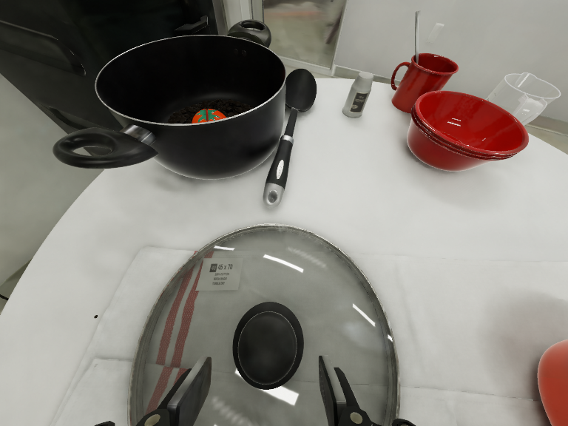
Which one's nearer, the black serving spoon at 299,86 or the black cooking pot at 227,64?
It looks like the black cooking pot is nearer.

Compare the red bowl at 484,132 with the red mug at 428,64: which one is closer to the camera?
I'd say the red bowl.

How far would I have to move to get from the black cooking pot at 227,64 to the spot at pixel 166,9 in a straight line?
About 214 mm, straight-line.

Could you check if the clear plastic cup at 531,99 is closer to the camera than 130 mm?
No.

